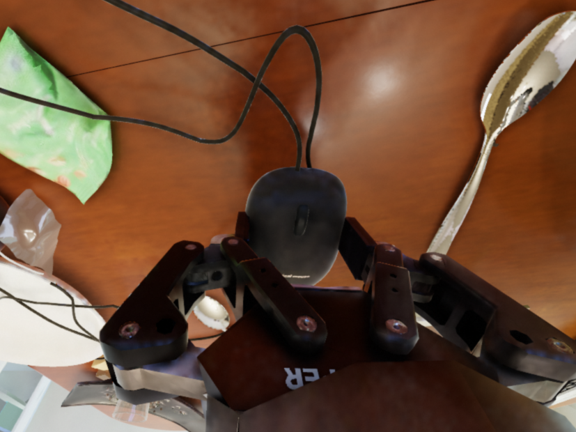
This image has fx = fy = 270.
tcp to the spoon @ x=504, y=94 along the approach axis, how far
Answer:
To be level with the spoon @ x=504, y=94, the gripper must still advance 4.2 centimetres.
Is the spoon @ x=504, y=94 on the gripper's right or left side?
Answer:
Measured against the claw, the spoon @ x=504, y=94 lies right.
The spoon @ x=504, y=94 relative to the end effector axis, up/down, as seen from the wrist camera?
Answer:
In gripper coordinates, the vertical delta from the gripper's pointing axis to the spoon @ x=504, y=94 is 7.5 centimetres up.
